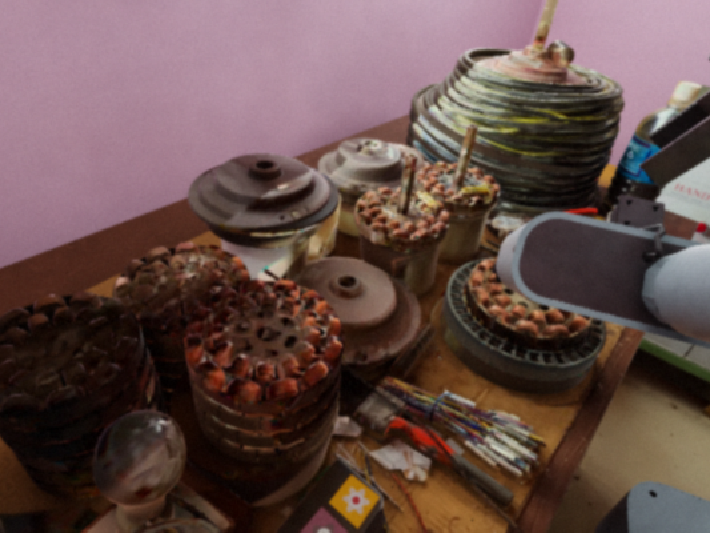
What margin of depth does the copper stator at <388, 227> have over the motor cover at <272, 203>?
The copper stator at <388, 227> is 0.080 meters farther back.
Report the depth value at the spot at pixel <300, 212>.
Roughly 0.488 meters.
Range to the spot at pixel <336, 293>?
That's 0.508 meters.
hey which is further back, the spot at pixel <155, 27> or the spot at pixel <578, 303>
The spot at pixel <155, 27> is the more distant one.
